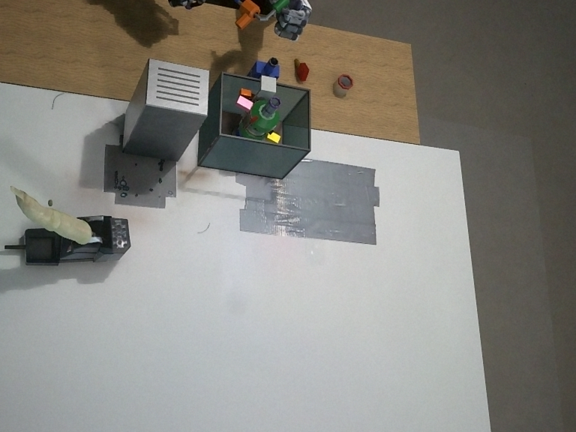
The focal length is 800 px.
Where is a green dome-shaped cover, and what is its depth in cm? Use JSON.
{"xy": [266, 124], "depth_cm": 161.0}
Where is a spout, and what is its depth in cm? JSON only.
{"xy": [249, 11], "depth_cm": 157.4}
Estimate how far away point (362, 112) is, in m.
1.899
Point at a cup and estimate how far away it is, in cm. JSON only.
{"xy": [344, 82], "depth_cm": 189.6}
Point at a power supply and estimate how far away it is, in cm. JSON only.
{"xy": [173, 95], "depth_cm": 146.9}
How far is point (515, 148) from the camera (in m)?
3.061
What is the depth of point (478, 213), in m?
2.890
